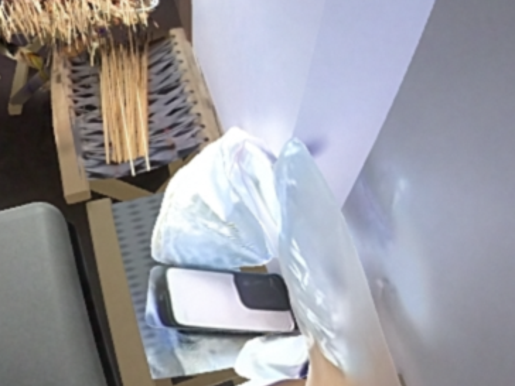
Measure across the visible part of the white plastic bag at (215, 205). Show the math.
Real size: about 15.2 cm
Edges: (215, 141), (215, 268)
Apparent size = 268 - 141 = 127 px
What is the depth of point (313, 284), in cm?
32.8
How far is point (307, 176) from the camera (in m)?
0.336
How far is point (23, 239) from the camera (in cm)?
60.1
